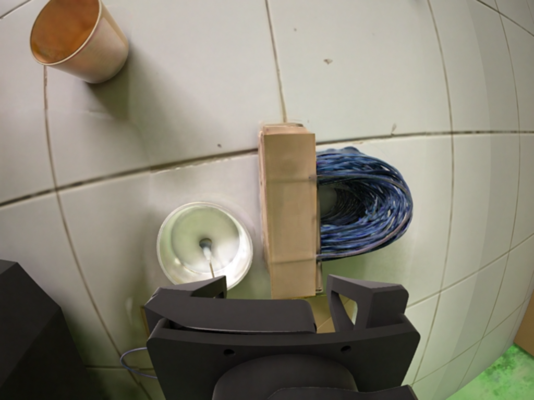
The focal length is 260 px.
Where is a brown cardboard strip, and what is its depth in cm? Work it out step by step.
Location: (291, 186)
Opposite edges: (267, 217), (316, 215)
Span in pixels = sqrt((316 - 267)^2 + (217 - 215)^2) = 49 px
Actual span: about 4.5 cm
Distance = focal length * actual span / span in pixels = 260 * 4.5 / 49 = 23.9 cm
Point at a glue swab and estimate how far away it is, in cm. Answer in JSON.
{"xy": [206, 245], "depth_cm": 29.5}
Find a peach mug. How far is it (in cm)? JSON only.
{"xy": [61, 32], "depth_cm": 17.8}
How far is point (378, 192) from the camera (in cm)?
28.8
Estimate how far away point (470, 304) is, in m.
0.47
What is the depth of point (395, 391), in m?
0.05
